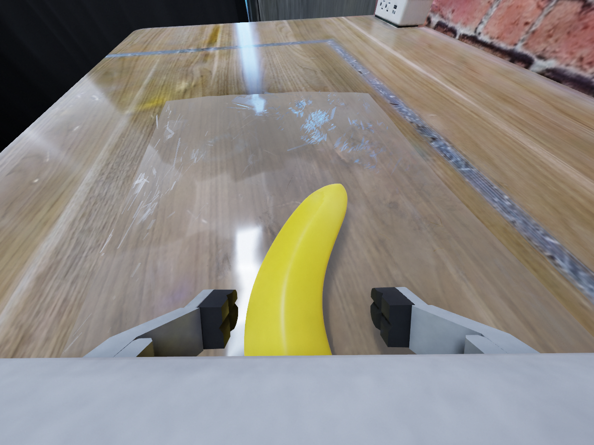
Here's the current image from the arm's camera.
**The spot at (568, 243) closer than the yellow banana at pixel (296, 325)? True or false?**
False.

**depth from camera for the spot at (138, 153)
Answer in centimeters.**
19 centimeters.

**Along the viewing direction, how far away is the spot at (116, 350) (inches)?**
2 inches.

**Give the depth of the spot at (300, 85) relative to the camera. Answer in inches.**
11 inches.

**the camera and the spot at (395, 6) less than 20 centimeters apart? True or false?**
False.

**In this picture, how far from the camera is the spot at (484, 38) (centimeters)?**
36 centimeters.

